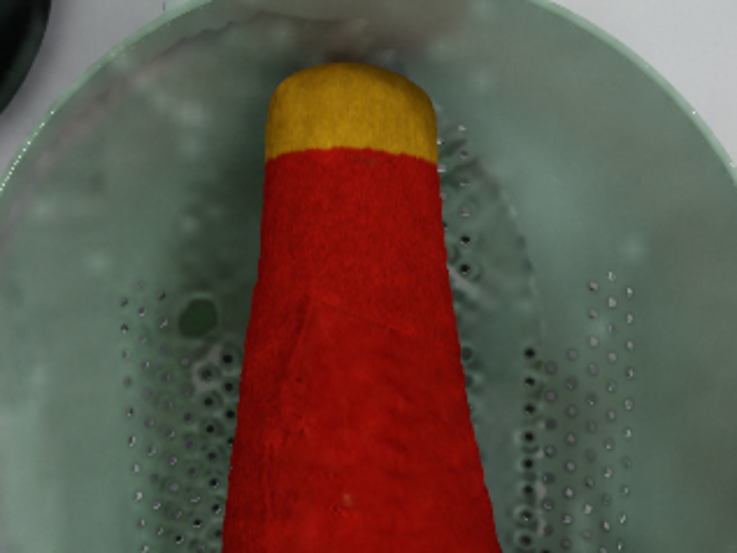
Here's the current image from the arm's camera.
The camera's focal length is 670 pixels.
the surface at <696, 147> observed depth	0.122 m
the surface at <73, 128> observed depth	0.131 m
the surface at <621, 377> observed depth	0.189 m
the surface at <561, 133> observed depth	0.166 m
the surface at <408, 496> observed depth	0.127 m
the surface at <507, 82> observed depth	0.158 m
